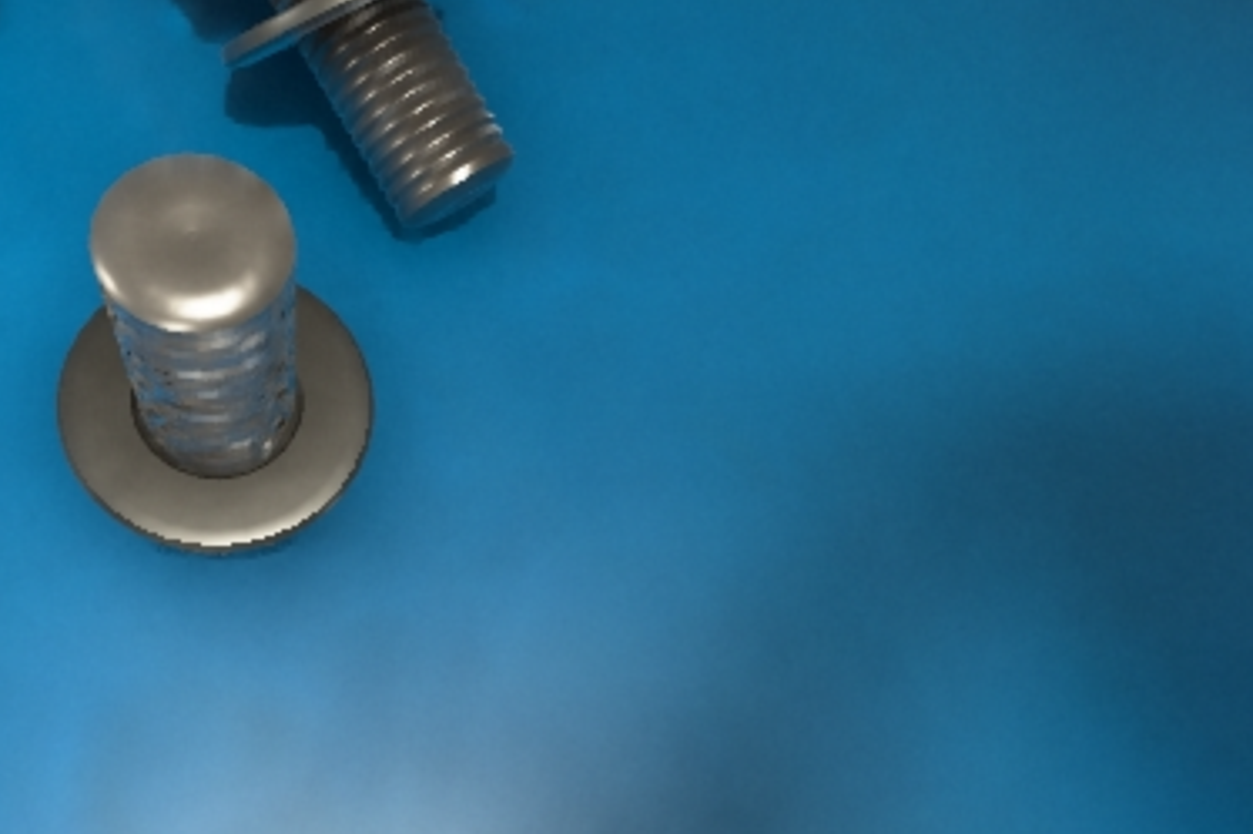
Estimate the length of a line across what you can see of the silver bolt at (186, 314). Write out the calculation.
Actual size ≈ 1.5 cm
Edges: (110, 316), (294, 312)
Size in pixels = sqrt((294 - 110)^2 + (316 - 312)^2) = 184 px
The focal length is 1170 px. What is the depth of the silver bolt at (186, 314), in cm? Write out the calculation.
Depth = focal length * actual size / size in pixels = 1170 * 1.5 / 184 = 9.5 cm
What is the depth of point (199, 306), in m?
0.091
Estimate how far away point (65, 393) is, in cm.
12.2
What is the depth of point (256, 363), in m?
0.101
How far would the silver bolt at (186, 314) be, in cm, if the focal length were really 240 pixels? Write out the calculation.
Depth = focal length * actual size / size in pixels = 240 * 1.5 / 184 = 2.0 cm
